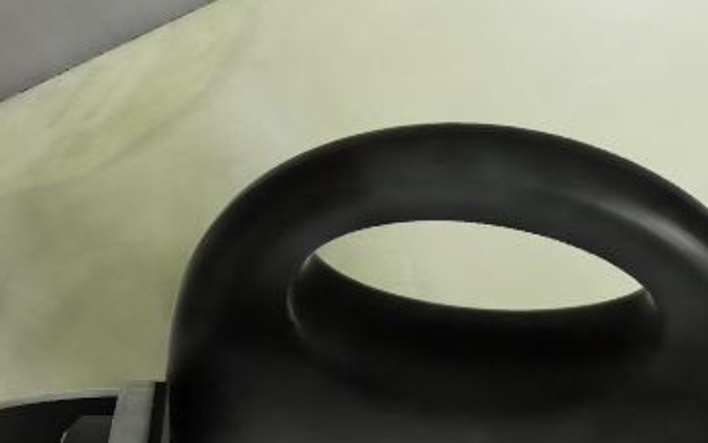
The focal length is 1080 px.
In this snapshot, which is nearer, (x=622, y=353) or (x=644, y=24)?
(x=622, y=353)

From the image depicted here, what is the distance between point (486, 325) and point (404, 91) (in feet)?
0.58

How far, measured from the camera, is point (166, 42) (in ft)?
0.98

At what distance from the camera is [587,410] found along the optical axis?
0.14 m

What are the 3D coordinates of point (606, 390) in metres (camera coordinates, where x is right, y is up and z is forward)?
(0.032, -0.021, 0.138)

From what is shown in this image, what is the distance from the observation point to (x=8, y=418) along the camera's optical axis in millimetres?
205

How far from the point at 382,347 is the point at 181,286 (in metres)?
0.03

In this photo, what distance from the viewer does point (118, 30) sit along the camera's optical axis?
0.30 meters

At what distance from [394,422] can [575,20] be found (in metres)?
0.20

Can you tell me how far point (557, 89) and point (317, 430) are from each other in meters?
0.20

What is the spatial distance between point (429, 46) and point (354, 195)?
18.9cm

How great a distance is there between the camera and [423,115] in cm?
31.9

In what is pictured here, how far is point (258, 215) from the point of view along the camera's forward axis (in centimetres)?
13.1

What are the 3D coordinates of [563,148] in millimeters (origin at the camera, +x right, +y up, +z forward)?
(24, 8, 125)

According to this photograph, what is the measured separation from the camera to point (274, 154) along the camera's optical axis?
0.32 meters

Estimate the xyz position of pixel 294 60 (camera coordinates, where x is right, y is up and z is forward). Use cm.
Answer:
(-1.7, 4.6, 30.6)

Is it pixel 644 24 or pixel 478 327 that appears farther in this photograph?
pixel 644 24

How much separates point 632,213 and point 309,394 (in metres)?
0.05

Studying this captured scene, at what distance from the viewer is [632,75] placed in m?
0.32

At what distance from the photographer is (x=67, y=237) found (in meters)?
0.33
